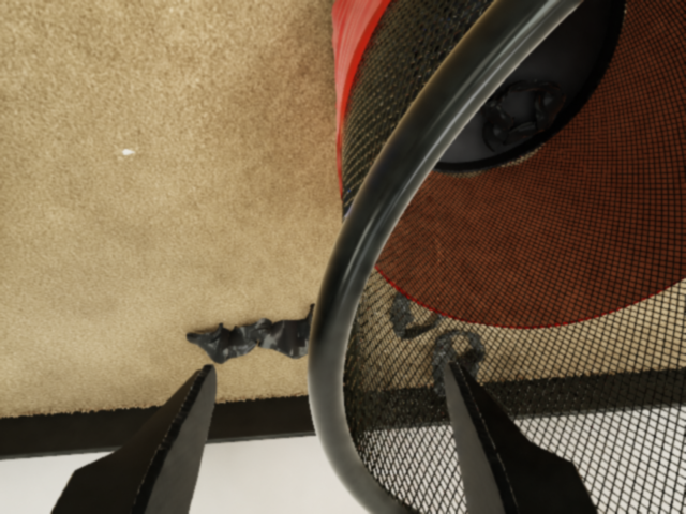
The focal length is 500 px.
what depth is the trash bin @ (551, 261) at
Somewhere near 29.7 centimeters.
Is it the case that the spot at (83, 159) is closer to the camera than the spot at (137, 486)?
no
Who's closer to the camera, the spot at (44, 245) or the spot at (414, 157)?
The spot at (414, 157) is closest.
